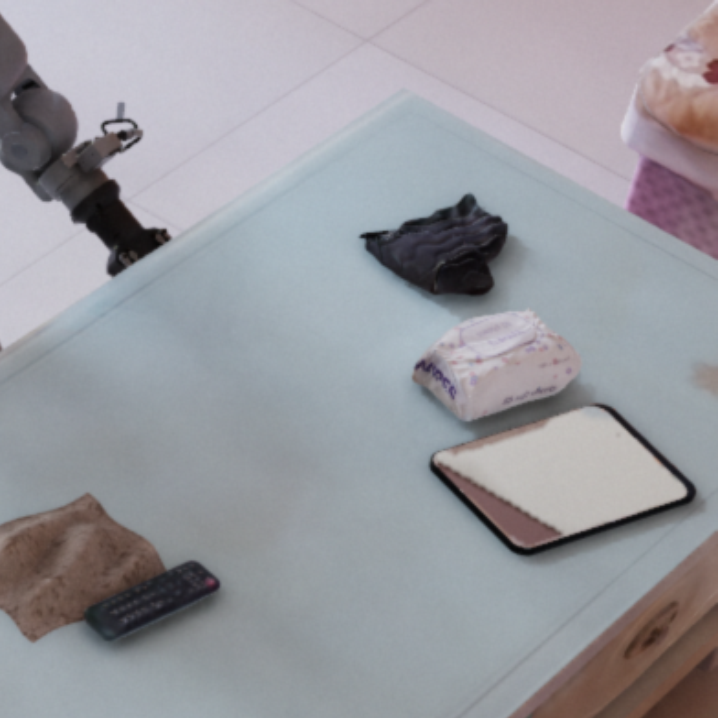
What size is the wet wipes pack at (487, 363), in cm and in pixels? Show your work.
True size ≈ 16.4 cm
Endpoints: (423, 384), (565, 339)
Apparent size = √((565 − 423)² + (384 − 339)²) = 149 px
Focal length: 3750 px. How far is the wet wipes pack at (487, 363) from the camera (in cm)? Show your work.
Distance from the camera = focal length × true size ÷ apparent size = 3750 × 16.4 ÷ 149 = 412.8 cm
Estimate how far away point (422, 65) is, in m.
5.444
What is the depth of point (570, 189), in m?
4.452
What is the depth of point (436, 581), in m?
3.845
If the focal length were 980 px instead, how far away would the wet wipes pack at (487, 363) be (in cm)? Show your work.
Distance from the camera = focal length × true size ÷ apparent size = 980 × 16.4 ÷ 149 = 107.9 cm
